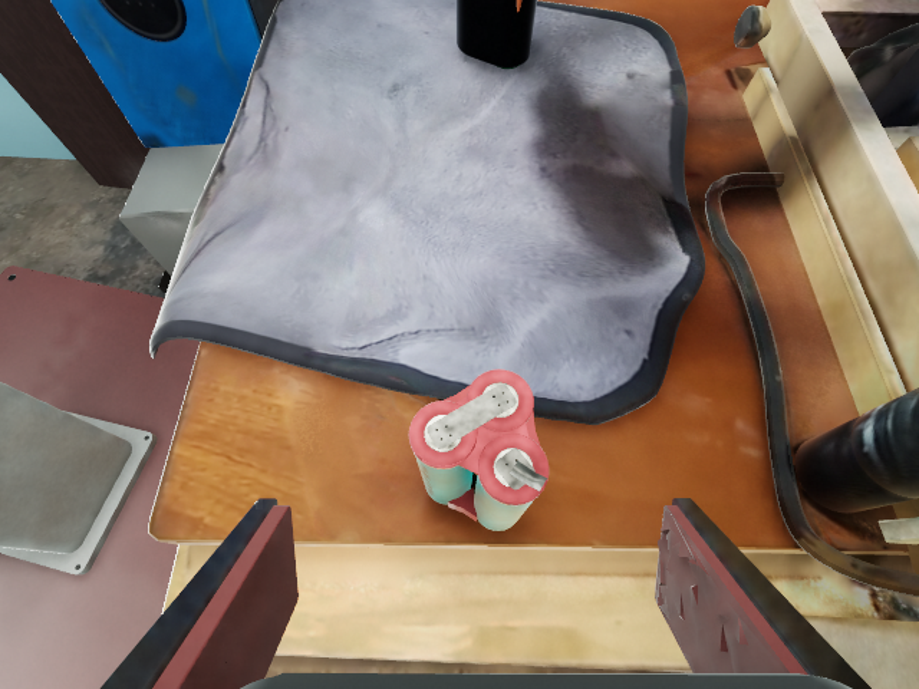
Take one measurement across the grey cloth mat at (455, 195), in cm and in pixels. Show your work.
Physical size ≈ 25.1 cm
Opposite edges: (218, 158), (697, 233)
Apparent size = √((697 − 218)² + (233 − 158)²) = 485 px
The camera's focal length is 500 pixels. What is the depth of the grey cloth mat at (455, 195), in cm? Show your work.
Depth = focal length × physical size / apparent size = 500 × 25.1 / 485 = 25.9 cm
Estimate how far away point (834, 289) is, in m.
0.223
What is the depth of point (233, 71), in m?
0.764
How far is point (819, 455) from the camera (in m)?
0.185
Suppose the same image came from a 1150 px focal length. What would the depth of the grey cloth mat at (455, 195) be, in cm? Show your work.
Depth = focal length × physical size / apparent size = 1150 × 25.1 / 485 = 59.5 cm
